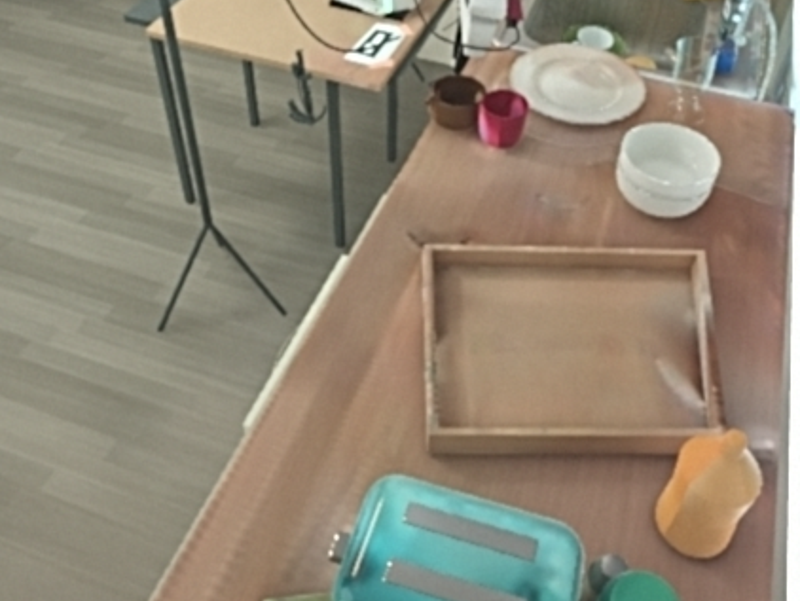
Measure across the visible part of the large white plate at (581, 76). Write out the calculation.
Actual size: about 26.9 cm
Edges: (509, 83), (644, 83)
Apparent size = 644 - 509 = 135 px
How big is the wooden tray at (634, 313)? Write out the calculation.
Actual size: about 40.4 cm
Edges: (425, 348), (716, 348)
Apparent size = 716 - 425 = 291 px
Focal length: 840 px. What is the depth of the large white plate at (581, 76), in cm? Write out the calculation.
Distance = focal length * actual size / apparent size = 840 * 26.9 / 135 = 167.4 cm
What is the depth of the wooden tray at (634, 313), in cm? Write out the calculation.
Distance = focal length * actual size / apparent size = 840 * 40.4 / 291 = 116.6 cm
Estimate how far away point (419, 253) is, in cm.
134.0
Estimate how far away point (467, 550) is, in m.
0.823
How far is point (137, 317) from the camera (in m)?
2.357
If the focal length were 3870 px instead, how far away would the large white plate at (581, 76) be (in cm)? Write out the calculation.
Distance = focal length * actual size / apparent size = 3870 * 26.9 / 135 = 771.1 cm
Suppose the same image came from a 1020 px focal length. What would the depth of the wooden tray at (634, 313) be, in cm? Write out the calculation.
Distance = focal length * actual size / apparent size = 1020 * 40.4 / 291 = 141.6 cm
